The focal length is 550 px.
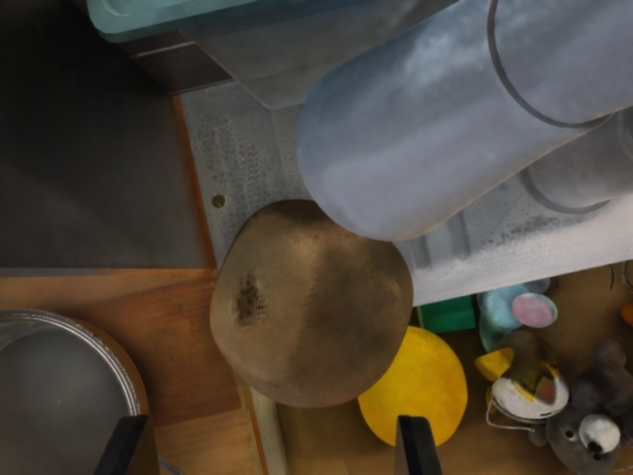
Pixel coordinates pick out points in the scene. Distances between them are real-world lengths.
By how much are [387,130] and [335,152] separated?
15mm

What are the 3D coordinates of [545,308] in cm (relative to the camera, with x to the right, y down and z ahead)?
(11.9, 3.7, 28.6)

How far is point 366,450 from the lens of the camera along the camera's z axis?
1.081 ft

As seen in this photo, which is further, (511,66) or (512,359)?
(512,359)

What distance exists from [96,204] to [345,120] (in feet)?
0.258

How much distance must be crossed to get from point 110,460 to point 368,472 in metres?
0.244

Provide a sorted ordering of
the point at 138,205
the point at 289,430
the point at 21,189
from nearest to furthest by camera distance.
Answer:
1. the point at 21,189
2. the point at 138,205
3. the point at 289,430

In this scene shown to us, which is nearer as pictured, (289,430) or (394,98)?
(394,98)

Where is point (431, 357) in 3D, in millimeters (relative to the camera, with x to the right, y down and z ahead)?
(59, 62, 283)

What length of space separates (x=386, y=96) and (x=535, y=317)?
0.244 meters

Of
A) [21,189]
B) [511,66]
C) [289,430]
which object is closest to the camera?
[511,66]

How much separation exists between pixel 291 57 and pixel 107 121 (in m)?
0.064

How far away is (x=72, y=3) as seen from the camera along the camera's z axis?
15.3cm

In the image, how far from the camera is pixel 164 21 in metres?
0.075

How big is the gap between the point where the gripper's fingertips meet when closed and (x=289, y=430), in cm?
20.4

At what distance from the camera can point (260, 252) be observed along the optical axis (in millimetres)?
189

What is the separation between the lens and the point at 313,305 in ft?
0.561

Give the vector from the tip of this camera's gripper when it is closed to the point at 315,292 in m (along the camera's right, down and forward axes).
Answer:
(0.010, -0.033, 0.032)

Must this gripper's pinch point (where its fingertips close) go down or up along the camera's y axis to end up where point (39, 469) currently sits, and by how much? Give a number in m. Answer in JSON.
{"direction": "down", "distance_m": 0.053}

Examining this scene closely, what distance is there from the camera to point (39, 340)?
0.247 m

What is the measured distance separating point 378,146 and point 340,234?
3.81 inches

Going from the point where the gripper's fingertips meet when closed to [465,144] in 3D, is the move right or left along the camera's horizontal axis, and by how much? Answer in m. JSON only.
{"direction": "right", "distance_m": 0.030}

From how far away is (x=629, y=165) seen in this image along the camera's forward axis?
175 mm

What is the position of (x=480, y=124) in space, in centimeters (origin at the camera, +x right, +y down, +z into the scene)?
(2.0, -1.4, 6.7)

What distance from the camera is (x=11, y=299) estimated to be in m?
0.248

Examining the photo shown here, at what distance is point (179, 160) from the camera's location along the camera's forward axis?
0.767 feet

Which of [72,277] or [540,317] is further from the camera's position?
[540,317]
